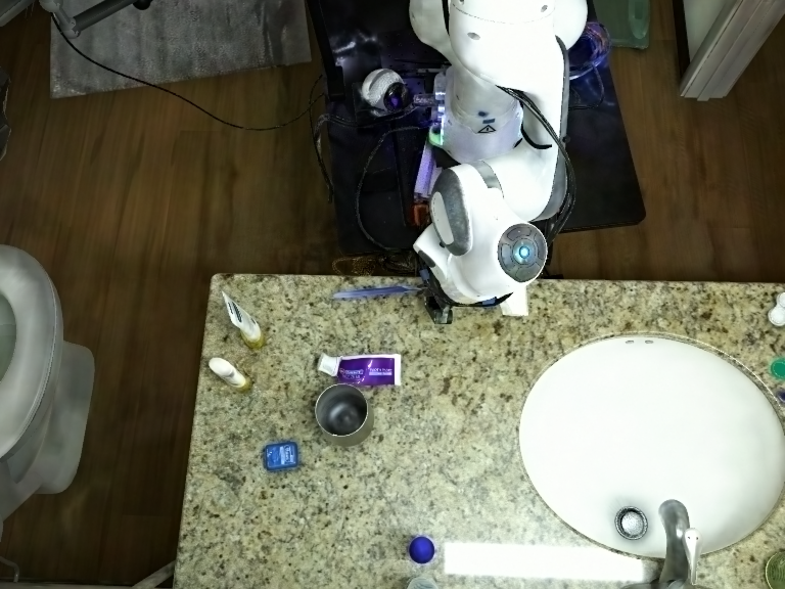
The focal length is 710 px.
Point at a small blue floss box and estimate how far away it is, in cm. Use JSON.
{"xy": [279, 453], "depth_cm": 112.1}
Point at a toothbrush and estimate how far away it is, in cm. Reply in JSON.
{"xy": [401, 288], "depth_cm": 118.9}
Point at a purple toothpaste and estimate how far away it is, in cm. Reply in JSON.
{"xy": [366, 369], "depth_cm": 116.0}
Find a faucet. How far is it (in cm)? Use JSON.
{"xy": [690, 544], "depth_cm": 96.0}
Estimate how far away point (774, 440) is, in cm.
116.8
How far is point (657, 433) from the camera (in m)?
1.267
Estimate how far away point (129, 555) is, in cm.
190.2
